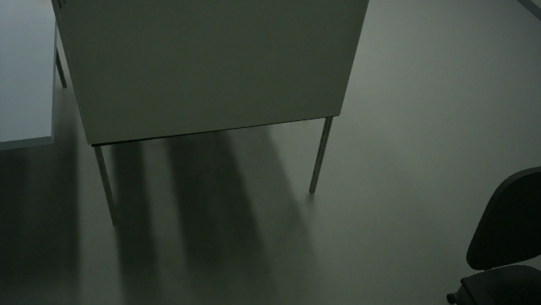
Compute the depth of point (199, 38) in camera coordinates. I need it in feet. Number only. 6.7
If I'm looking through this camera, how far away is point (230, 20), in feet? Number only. 6.6
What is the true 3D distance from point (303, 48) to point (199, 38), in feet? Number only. 1.6
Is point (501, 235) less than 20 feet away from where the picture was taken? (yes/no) yes
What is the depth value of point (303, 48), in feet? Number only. 7.3
